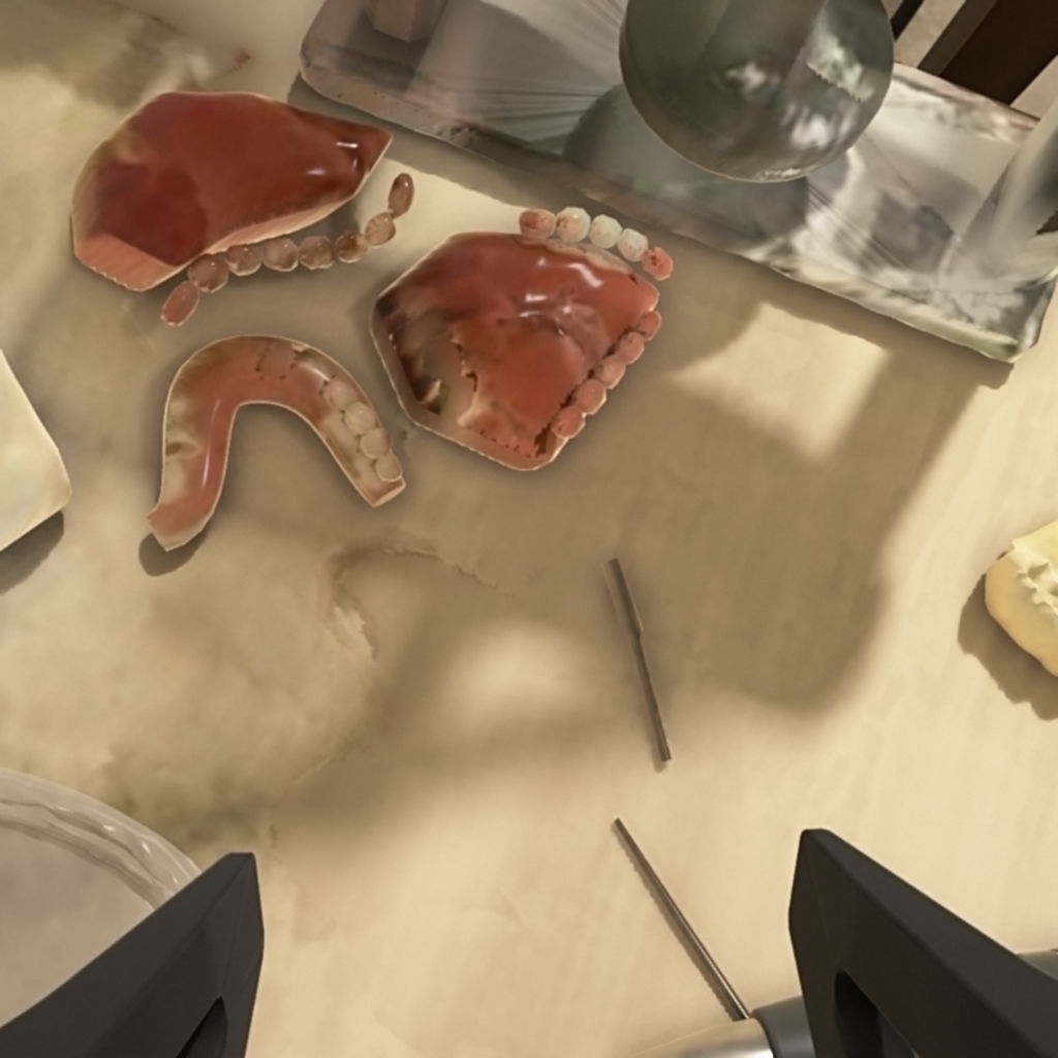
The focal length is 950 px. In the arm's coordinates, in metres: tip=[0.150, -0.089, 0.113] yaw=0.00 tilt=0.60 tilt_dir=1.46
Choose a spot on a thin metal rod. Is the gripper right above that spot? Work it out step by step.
Thin metal rod: pixel (708, 964)
Spot straight below the gripper: (480, 810)
Error right in the image ~ 0.047 m
Error up in the image ~ -0.031 m
Image right, in the arm's axes = (cos(yaw), sin(yaw)) = (cos(0.00), sin(0.00)) = (1.000, 0.000)
Image up, in the arm's axes = (-sin(yaw), cos(yaw)) = (0.000, 1.000)
Move = error right * image right + error up * image up = 0.047 * (1.000, 0.000) + (-0.031) * (0.000, 1.000) = (0.047, -0.031) m
Target = tip + move = (0.150, -0.089) + (0.047, -0.031) = (0.197, -0.120) m
Length of the move = sqrt(0.047**2 + (-0.031)**2) = 0.056 m
Lined up (within 0.02 m)? 0.056 >= 0.02, so no
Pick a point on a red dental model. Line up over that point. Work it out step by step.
Red dental model: pixel (155, 220)
Spot straight below the gripper: (480, 810)
Error right in the image ~ -0.070 m
Error up in the image ~ 0.119 m
Image right, in the arm's axes = (cos(yaw), sin(yaw)) = (cos(0.00), sin(0.00)) = (1.000, 0.000)
Image up, in the arm's axes = (-sin(yaw), cos(yaw)) = (0.000, 1.000)
Move = error right * image right + error up * image up = -0.070 * (1.000, 0.000) + 0.119 * (0.000, 1.000) = (-0.070, 0.119) m
Target = tip + move = (0.150, -0.089) + (-0.070, 0.119) = (0.080, 0.030) m
Length of the move = sqrt((-0.070)**2 + 0.119**2) = 0.138 m
Lined up already (within 0.02 m)? 0.138 >= 0.02, so no
